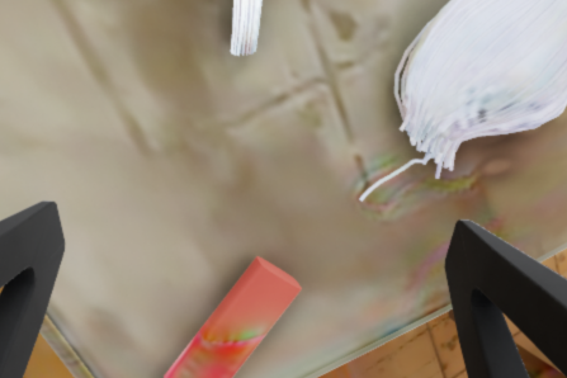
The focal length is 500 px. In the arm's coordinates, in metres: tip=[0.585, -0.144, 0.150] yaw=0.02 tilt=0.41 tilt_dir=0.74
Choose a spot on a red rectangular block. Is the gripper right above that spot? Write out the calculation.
Red rectangular block: at (202, 363)
Where the gripper would land: (191, 129)
Offset right in the image ~ 0.003 m
Offset up in the image ~ -0.101 m
Image right, in the arm's axes = (cos(yaw), sin(yaw)) = (cos(0.02), sin(0.02)) = (1.000, 0.020)
Image up, in the arm's axes = (-sin(yaw), cos(yaw)) = (-0.020, 1.000)
Move = offset right * image right + offset up * image up = 0.003 * (1.000, 0.020) + (-0.101) * (-0.020, 1.000) = (0.005, -0.101) m
Goal = tip + move = (0.585, -0.144) + (0.005, -0.101) = (0.590, -0.245) m
Length of the move = sqrt(0.005**2 + (-0.101)**2) = 0.101 m
Lined up (within 0.02 m)? 0.101 >= 0.02, so no
